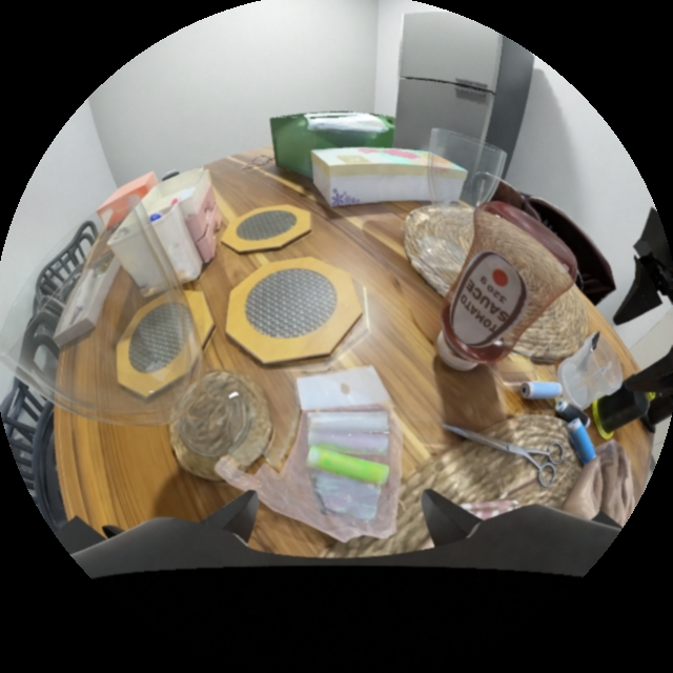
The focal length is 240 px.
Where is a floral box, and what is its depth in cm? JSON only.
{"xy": [345, 159], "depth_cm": 32.2}
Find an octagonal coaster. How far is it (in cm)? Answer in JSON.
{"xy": [266, 313], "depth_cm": 22.5}
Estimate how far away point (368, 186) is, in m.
0.348
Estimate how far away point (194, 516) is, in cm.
12.4
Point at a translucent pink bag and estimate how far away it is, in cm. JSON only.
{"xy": [344, 469], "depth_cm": 13.2}
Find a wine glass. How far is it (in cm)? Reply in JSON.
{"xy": [83, 317], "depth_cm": 3.5}
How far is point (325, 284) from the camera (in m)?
0.247
